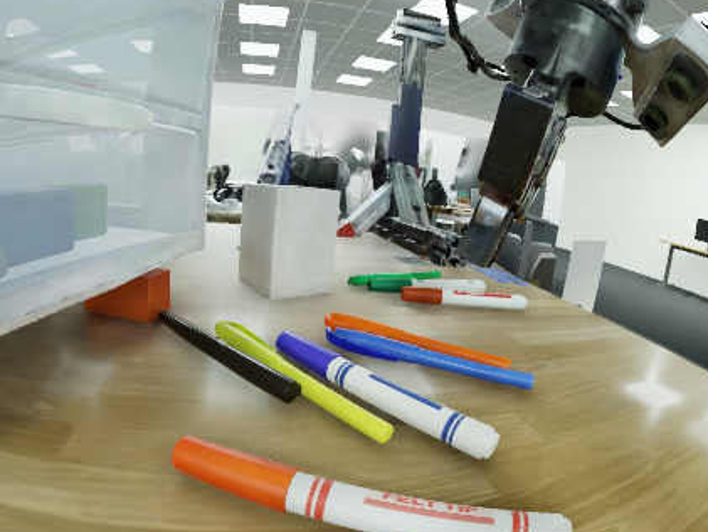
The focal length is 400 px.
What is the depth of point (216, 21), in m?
0.216
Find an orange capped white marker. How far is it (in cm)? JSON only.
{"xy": [535, 529], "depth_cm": 9.3}
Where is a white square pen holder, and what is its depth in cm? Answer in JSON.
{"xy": [291, 236], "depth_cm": 32.8}
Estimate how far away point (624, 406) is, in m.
0.187
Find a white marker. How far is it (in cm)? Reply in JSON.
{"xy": [480, 438], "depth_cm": 14.4}
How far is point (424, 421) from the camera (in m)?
0.161
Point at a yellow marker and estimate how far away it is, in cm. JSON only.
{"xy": [323, 393], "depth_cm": 17.9}
